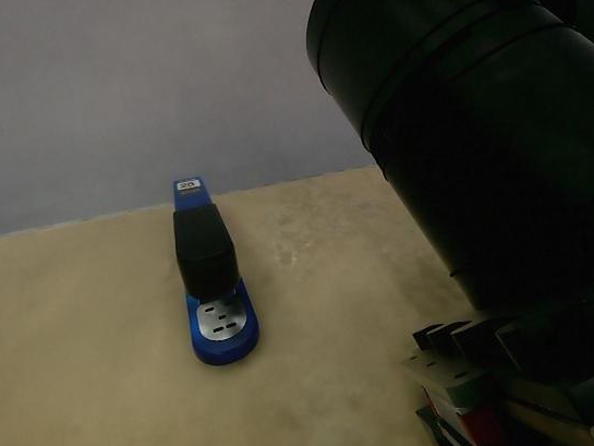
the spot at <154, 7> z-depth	250 millimeters
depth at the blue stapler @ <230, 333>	149 millimeters
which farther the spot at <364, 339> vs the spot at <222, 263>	the spot at <364, 339>
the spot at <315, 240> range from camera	228 millimeters
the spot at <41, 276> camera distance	202 millimeters
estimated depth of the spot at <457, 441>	61 millimeters
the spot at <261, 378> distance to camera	140 millimeters
